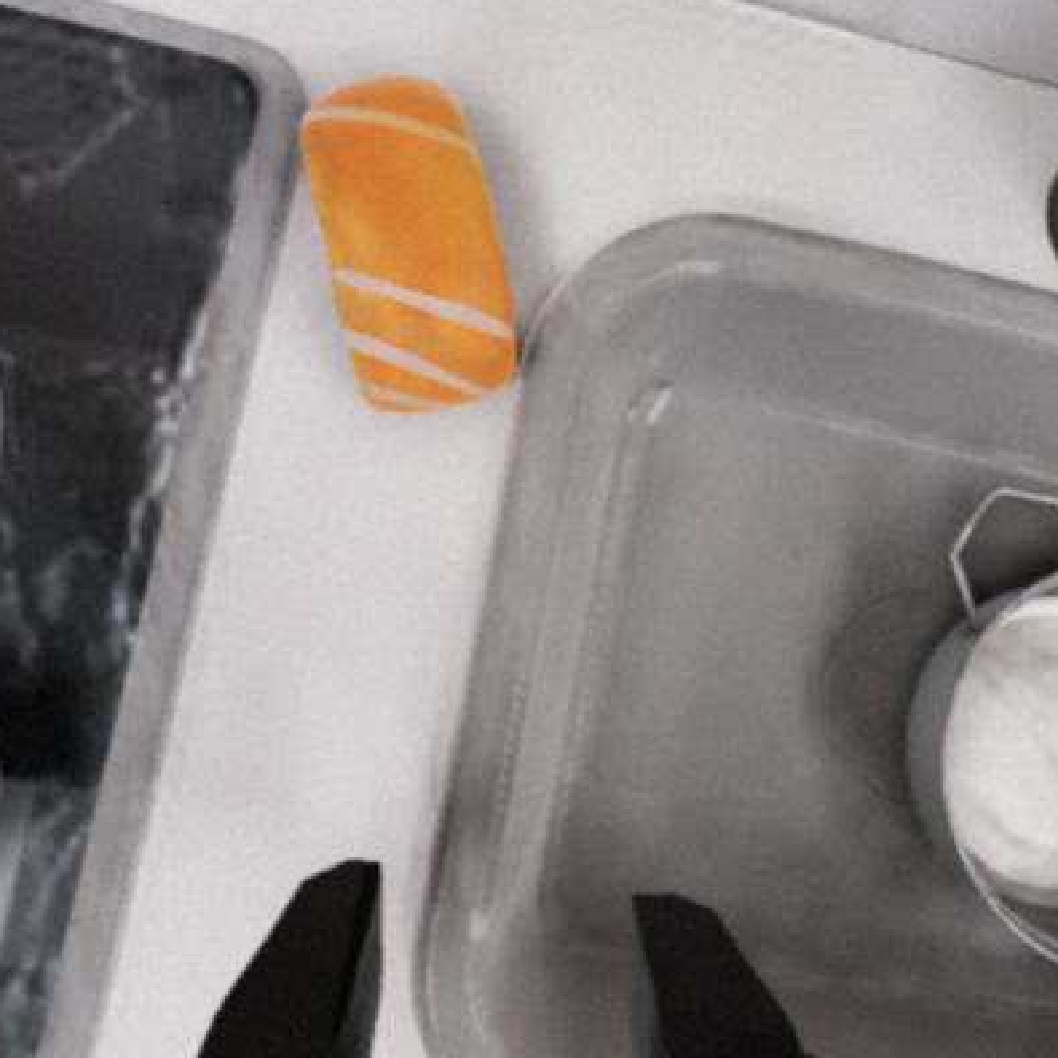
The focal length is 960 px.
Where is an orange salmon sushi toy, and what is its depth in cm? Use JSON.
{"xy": [411, 178], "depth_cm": 15.8}
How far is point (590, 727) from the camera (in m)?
0.246
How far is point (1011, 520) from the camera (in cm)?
26.7
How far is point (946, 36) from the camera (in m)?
0.199
